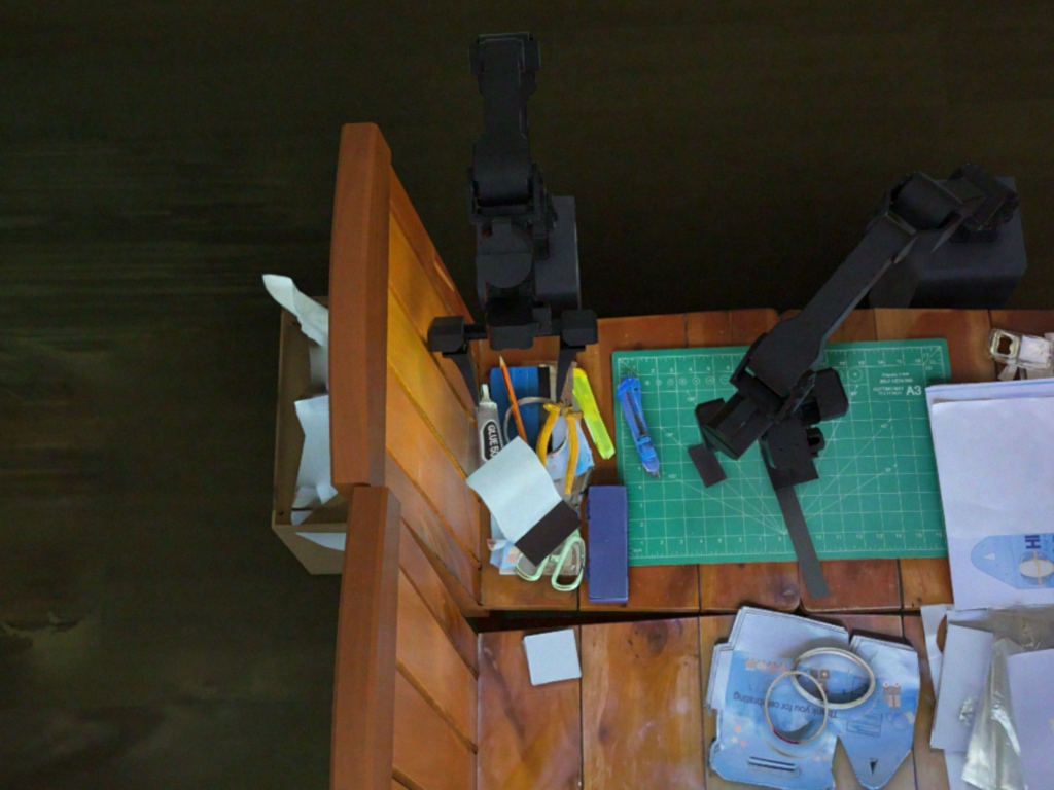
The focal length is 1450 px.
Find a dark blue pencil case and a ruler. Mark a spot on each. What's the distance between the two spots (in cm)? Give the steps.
Dark blue pencil case: at (605, 518), depth ≈ 187.3 cm
Ruler: at (796, 522), depth ≈ 187.6 cm
Difference across the image ≈ 24.7 cm
Depth difference = 187.6 − 187.3 = 0.3 cm
Straight-line distance = √(difference across the image² + depth difference²) = √(24.7² + 0.3²) = 24.7 cm
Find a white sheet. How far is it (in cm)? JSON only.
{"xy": [932, 616], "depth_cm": 182.4}
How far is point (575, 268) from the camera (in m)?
2.03
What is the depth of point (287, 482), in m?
2.09
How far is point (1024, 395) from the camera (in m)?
1.90
